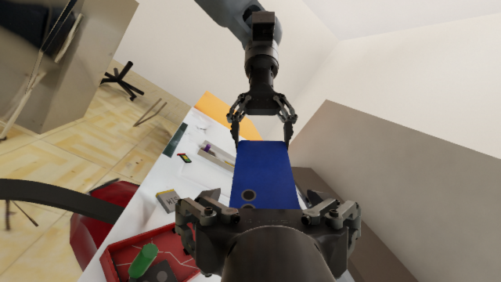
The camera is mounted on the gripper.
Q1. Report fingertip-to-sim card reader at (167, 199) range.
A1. About 20.6 cm

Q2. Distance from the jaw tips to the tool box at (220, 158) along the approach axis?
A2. About 40.5 cm

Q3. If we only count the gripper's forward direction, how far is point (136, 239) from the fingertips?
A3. About 0.9 cm

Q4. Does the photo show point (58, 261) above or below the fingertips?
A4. Below

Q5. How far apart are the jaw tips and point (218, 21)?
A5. About 38.4 cm

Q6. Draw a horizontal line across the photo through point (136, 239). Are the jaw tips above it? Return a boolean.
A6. True

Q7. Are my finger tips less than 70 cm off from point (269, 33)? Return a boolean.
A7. True

